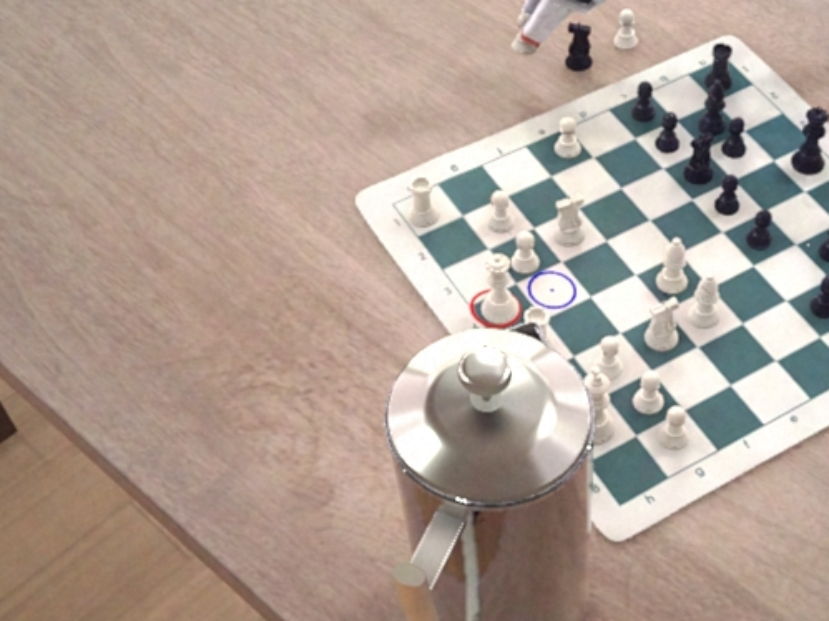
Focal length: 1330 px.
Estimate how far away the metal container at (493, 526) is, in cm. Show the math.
Actual span ~ 9.6 cm
Edge pixels: (407, 531), (591, 521)
Apparent span = sqrt((591 - 407)**2 + (531 - 521)**2) = 184 px
Depth = focal length * actual span / apparent span = 1330 * 9.6 / 184 = 69.4 cm
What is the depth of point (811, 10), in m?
1.128
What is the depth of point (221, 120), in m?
1.047
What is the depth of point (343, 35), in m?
1.106
